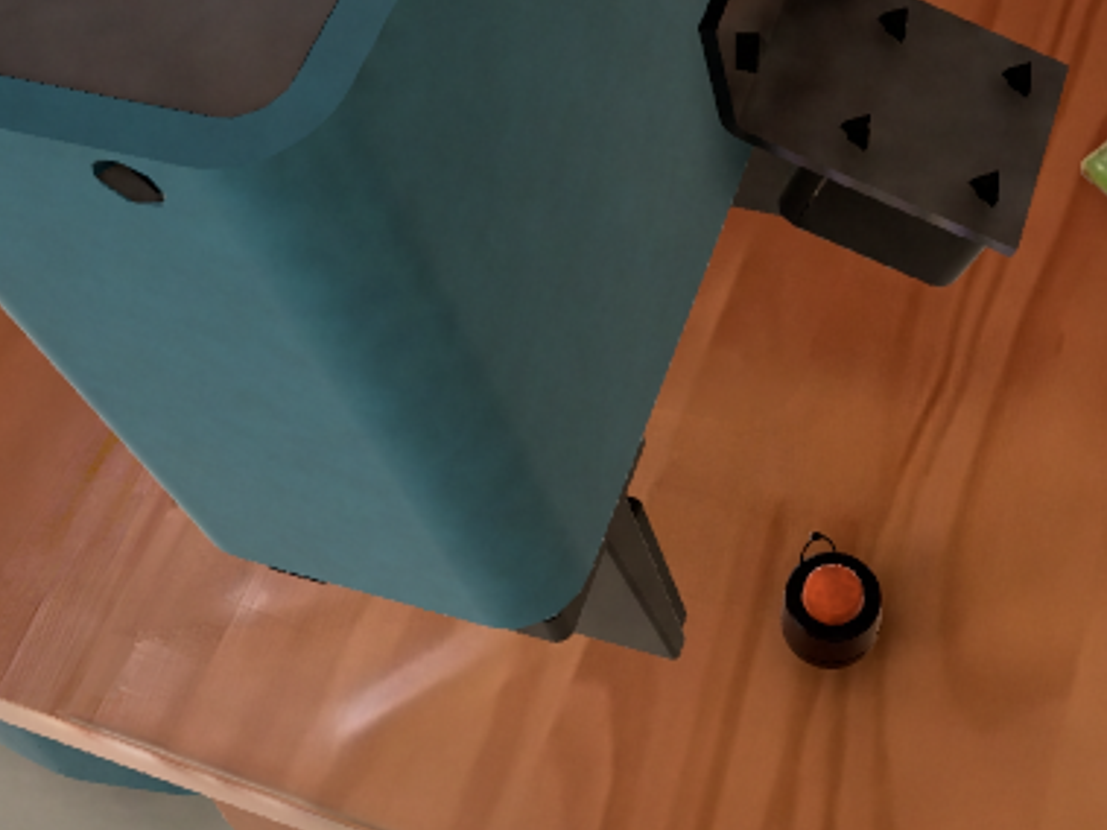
To grasp the short black cylinder, what opening width is needed?
a: 2.8 cm
b: 4.8 cm
Answer: a
